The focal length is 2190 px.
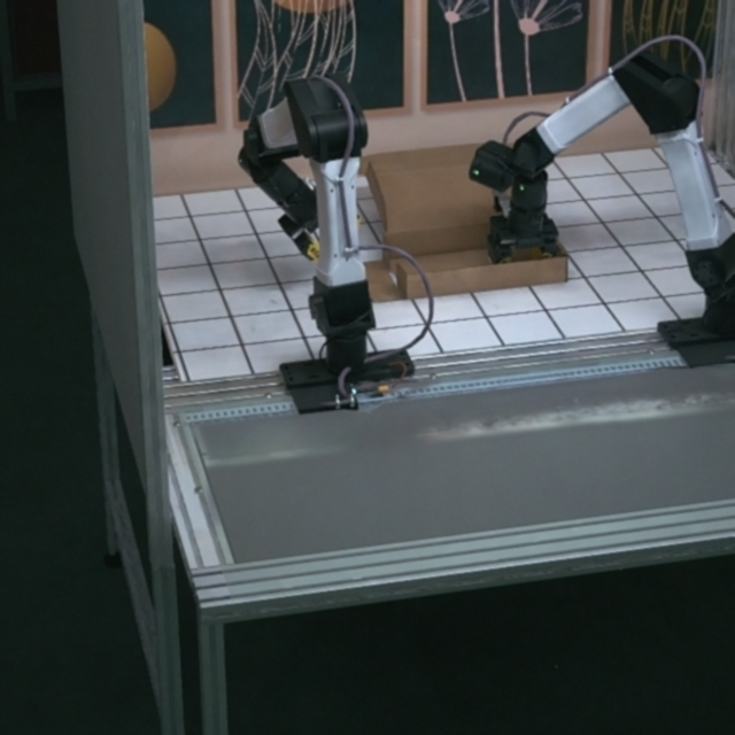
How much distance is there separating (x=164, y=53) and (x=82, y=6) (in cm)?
55.9

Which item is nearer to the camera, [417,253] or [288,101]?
[288,101]

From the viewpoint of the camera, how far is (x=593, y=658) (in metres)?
4.020

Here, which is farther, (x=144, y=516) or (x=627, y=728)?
(x=144, y=516)

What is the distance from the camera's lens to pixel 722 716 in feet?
12.691

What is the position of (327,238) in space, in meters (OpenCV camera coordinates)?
(-0.059, -0.192, 3.241)

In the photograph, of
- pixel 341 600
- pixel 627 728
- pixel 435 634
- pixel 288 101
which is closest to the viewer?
pixel 341 600

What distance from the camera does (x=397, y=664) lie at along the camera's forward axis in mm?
4007

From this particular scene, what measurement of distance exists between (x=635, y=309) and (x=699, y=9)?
80.2 cm

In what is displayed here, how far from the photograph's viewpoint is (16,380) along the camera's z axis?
4.964 meters

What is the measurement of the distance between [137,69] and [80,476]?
2.020 metres

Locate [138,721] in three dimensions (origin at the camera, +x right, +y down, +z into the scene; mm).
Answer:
(-405, 626, 3860)

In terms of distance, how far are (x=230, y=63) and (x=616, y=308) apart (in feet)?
2.848

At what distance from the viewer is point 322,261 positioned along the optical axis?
3.270 metres

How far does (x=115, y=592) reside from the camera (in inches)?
166.01

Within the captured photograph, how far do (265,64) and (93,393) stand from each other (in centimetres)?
123.1

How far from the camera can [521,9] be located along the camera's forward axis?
399.3cm

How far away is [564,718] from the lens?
12.678ft

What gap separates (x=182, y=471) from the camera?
3.106 meters

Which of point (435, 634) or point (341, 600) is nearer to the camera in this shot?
point (341, 600)

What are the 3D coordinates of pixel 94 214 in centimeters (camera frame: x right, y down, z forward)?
(-43.9, -24.7, 351.5)

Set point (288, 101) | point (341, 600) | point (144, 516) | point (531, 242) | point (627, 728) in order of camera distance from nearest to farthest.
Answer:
point (341, 600)
point (288, 101)
point (531, 242)
point (627, 728)
point (144, 516)

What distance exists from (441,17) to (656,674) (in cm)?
125.6
